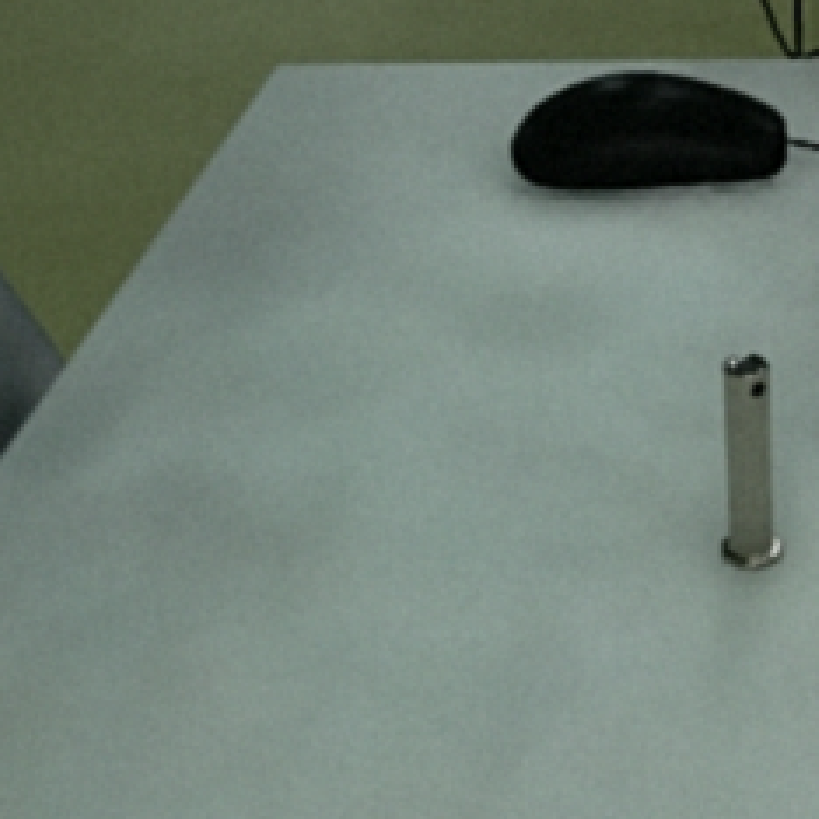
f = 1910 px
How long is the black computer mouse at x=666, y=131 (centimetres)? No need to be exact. 11
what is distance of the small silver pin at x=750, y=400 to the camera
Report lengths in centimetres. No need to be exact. 52
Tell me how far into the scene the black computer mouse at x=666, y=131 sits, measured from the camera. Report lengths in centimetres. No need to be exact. 74
